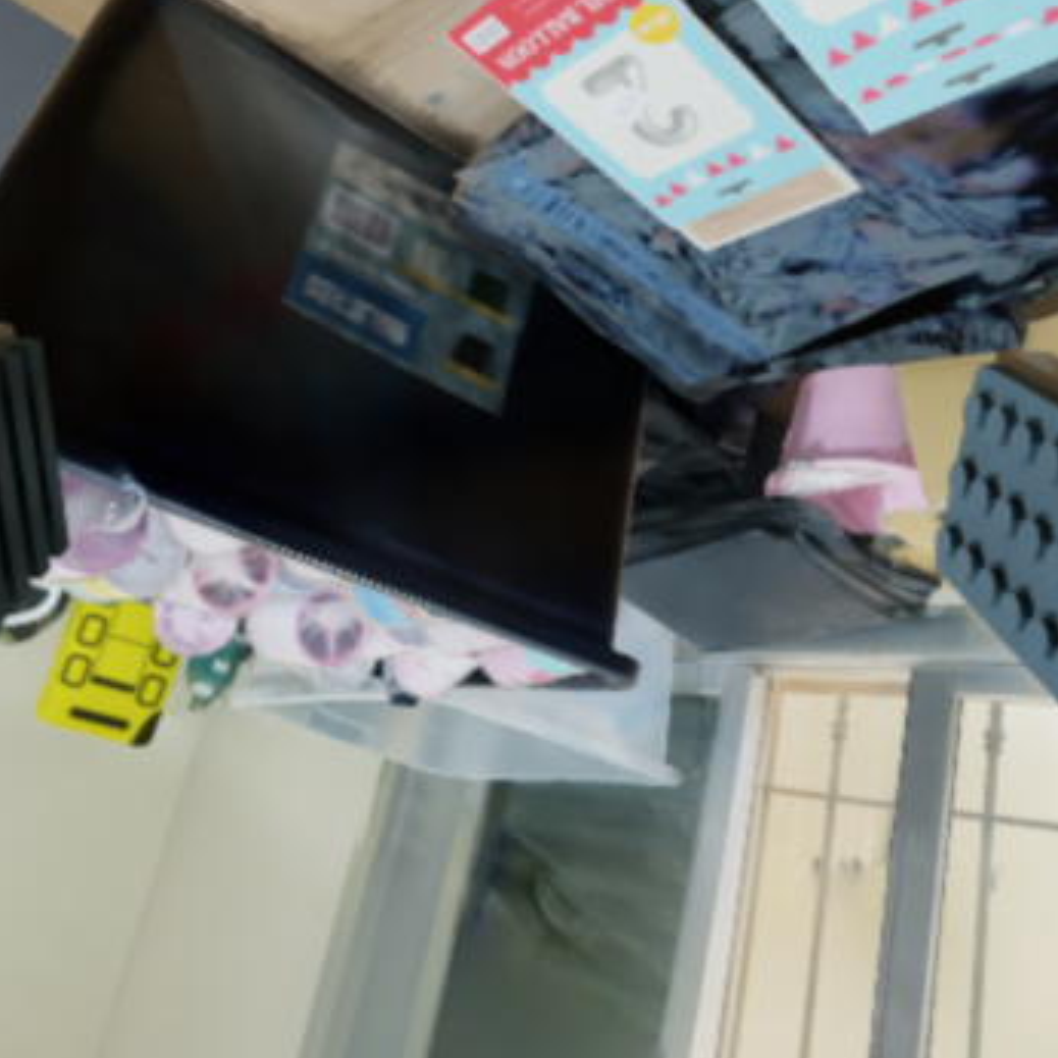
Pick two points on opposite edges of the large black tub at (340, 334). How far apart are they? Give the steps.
Real span: about 52.5 cm
Edge pixels: (7, 155), (626, 542)
Span in the image = sqrt((626 - 7)^2 + (542 - 155)^2) = 730 px
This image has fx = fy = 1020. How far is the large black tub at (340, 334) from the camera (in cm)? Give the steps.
Distance = focal length * real span / span in the image = 1020 * 52.5 / 730 = 73.4 cm
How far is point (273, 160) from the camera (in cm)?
72.0
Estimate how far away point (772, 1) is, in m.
0.532
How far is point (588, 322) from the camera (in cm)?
86.4
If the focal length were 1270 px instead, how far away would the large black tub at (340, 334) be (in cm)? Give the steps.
Distance = focal length * real span / span in the image = 1270 * 52.5 / 730 = 91.3 cm
